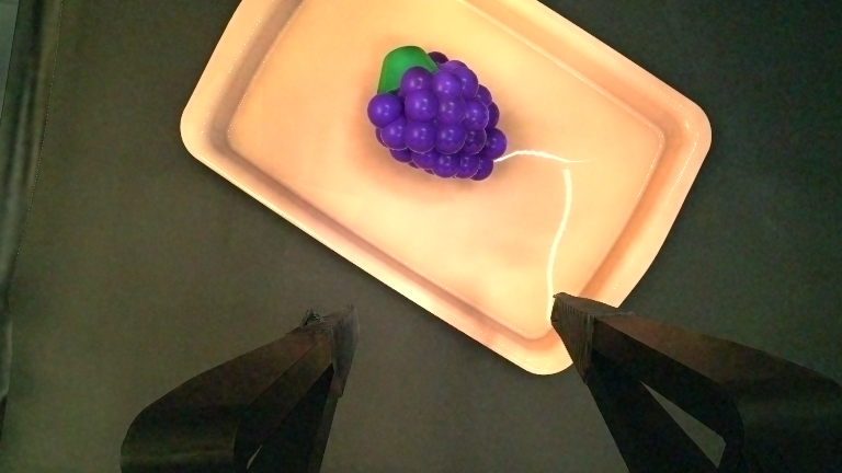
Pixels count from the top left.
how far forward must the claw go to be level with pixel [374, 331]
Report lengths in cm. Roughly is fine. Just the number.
4

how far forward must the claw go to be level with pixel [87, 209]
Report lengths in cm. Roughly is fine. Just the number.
7

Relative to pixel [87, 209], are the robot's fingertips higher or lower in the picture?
lower

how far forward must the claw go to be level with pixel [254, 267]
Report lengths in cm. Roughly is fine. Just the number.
6

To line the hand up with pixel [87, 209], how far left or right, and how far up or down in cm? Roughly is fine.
18 to the left / 1 up

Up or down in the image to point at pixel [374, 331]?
down

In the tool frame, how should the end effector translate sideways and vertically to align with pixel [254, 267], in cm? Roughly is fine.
9 to the left / 2 down

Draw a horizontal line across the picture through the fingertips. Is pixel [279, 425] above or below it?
below

